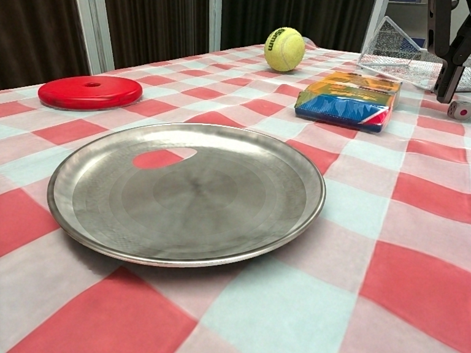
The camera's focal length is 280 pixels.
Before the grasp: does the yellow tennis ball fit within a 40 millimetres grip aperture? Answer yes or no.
No
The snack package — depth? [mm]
271
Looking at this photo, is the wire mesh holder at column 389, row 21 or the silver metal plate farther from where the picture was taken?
wire mesh holder
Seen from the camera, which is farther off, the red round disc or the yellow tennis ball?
yellow tennis ball
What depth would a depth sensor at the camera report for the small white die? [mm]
297
